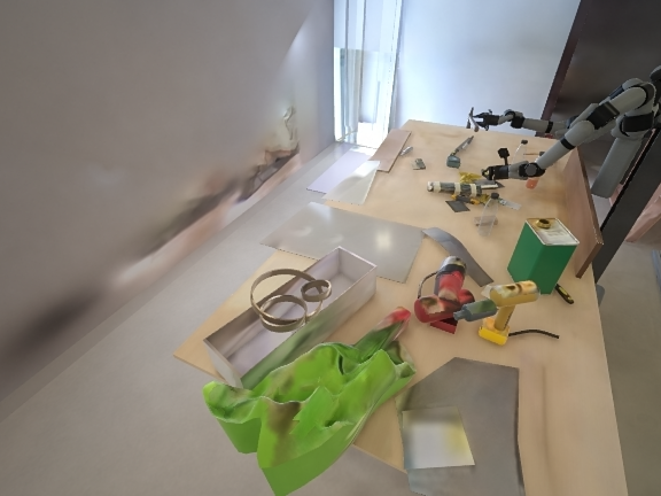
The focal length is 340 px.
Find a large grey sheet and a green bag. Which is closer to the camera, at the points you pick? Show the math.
Large grey sheet: pixel (317, 237), depth ≈ 147.9 cm
Green bag: pixel (316, 412), depth ≈ 70.0 cm
Comparison: 70.0 < 147.9
Closer to the camera: green bag
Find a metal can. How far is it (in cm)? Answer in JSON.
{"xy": [543, 239], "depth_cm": 108.9}
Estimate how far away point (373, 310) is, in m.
1.154
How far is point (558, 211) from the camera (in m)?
1.651
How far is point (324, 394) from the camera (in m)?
0.710
